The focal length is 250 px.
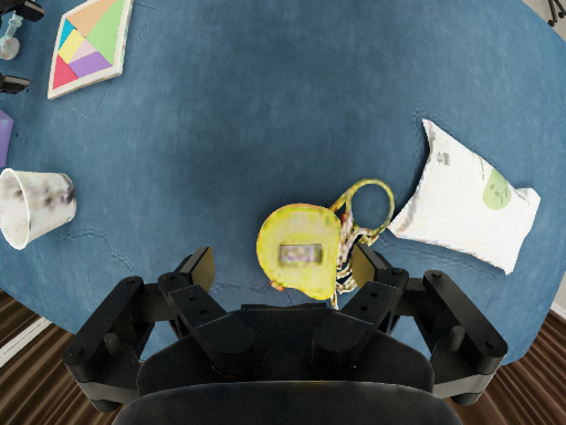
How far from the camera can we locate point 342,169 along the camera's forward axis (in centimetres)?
20.8

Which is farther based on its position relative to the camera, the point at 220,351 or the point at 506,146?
the point at 506,146

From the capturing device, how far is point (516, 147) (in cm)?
19.8

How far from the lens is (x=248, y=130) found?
0.663 feet

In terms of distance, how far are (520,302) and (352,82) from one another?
395 millimetres

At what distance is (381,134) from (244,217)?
141 mm

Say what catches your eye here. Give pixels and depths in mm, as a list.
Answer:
- red triangle tile (62,70): 175 mm
- white tissue packet (465,183): 181 mm
- yellow tape measure (311,259): 193 mm
- green triangle tile (102,40): 170 mm
- orange triangle tile (93,14): 161 mm
- small yellow square tile (70,47): 169 mm

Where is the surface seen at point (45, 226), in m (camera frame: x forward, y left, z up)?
(0.169, 0.233, -0.014)

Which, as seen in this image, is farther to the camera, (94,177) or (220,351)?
(94,177)

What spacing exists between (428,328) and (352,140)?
160 mm

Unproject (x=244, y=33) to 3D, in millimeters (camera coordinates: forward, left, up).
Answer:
(183, 34, 159)

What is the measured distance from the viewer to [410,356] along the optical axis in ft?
0.181

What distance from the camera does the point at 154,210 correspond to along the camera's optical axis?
21.7 cm

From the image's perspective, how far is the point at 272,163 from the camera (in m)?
0.208

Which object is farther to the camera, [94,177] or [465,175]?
[94,177]

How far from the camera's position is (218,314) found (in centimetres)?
7.0

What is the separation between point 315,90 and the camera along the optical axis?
19.4 cm

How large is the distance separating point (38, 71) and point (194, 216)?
0.311 meters
